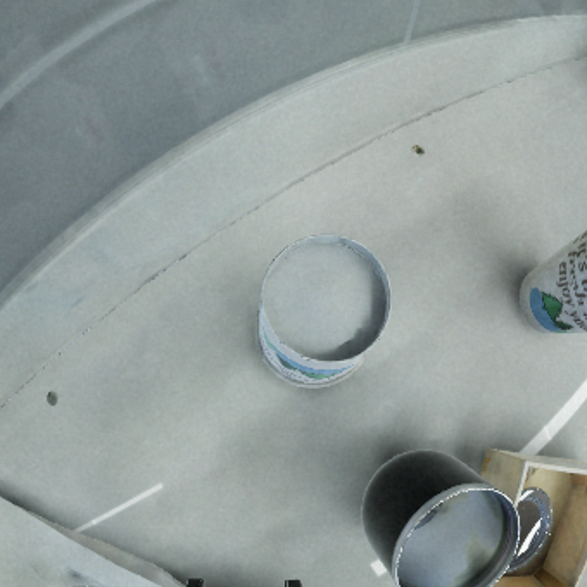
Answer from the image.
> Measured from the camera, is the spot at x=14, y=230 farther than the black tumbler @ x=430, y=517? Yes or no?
no
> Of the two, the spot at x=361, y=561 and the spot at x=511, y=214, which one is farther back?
the spot at x=511, y=214
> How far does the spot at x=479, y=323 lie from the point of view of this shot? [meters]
0.280 m
